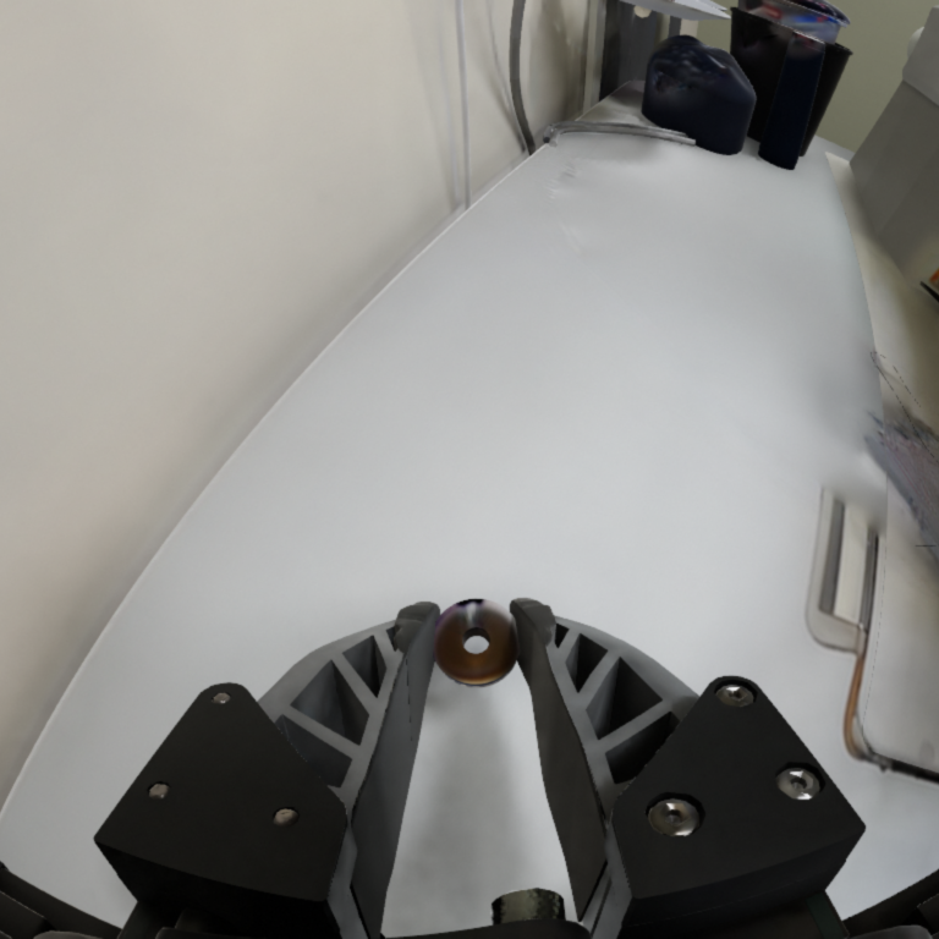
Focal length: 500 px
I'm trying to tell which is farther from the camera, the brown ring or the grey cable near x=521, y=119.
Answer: The grey cable
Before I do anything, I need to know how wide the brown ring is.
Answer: About 0.019 m
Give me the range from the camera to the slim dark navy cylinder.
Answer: About 0.294 m
